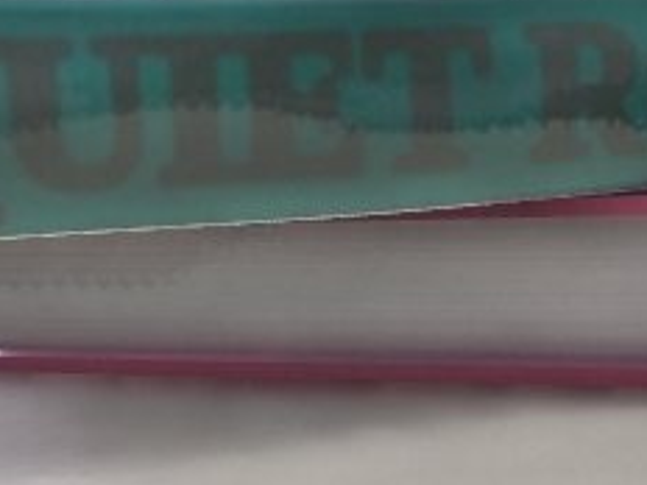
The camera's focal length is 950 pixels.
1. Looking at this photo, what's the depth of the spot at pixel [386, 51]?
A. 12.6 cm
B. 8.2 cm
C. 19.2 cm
A
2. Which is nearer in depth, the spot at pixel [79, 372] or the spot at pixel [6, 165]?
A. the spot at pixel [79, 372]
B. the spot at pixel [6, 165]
B
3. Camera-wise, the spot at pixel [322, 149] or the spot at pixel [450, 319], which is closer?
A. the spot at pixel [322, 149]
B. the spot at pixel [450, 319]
A
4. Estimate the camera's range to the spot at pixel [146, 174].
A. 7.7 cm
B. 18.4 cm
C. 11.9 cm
C
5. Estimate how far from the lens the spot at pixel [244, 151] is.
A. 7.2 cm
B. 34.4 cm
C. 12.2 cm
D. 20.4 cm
C
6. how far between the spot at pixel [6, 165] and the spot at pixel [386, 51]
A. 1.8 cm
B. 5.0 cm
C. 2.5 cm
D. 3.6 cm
B
